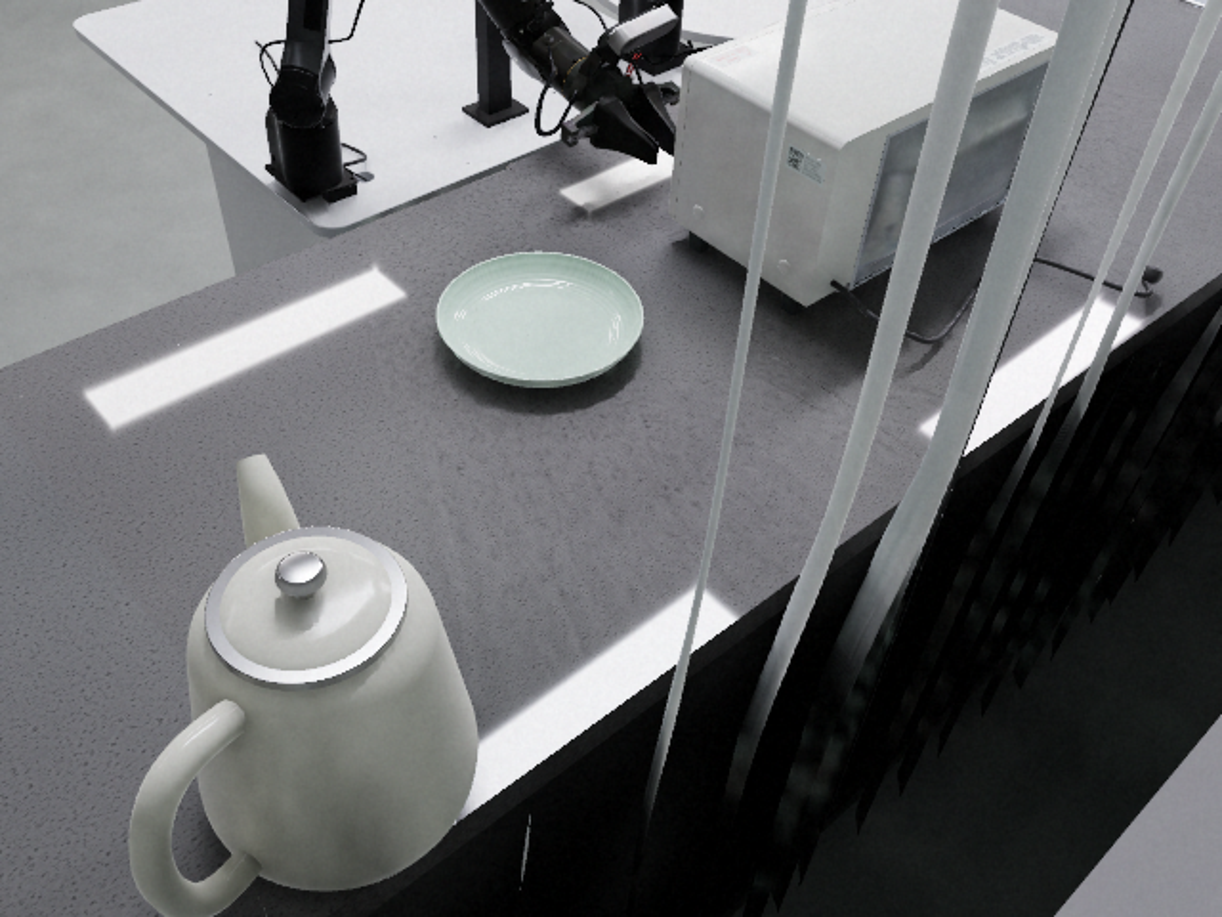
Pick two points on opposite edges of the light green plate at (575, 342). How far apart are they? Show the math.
Real size ≈ 19.4 cm
Opposite edges: (437, 319), (643, 319)
Size in pixels = 643 − 437 = 206 px
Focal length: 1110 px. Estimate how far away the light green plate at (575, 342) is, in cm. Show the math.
Depth = focal length × real size / size in pixels = 1110 × 19.4 / 206 = 104.5 cm
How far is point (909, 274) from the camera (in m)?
0.603
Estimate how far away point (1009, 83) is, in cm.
108.8
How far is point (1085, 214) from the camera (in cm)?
127.0
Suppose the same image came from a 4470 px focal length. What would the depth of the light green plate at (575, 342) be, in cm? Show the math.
Depth = focal length × real size / size in pixels = 4470 × 19.4 / 206 = 421.0 cm
